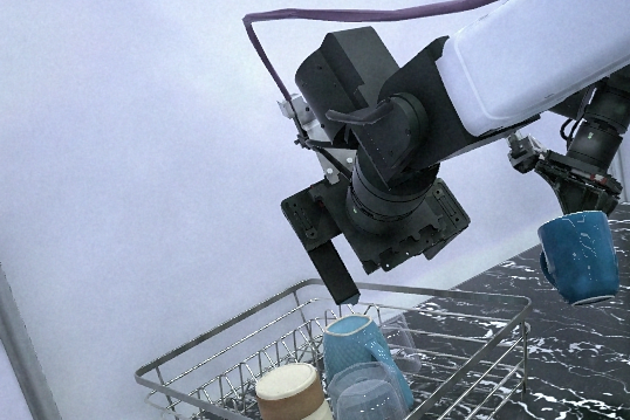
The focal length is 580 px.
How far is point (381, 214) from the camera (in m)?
0.425
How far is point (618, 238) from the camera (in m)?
1.114
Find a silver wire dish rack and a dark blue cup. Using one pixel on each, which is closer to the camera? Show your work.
Silver wire dish rack: pixel (446, 386), depth ≈ 52.8 cm
Dark blue cup: pixel (574, 256), depth ≈ 67.8 cm
Depths: 52.8 < 67.8
Answer: silver wire dish rack
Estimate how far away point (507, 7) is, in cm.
27.7
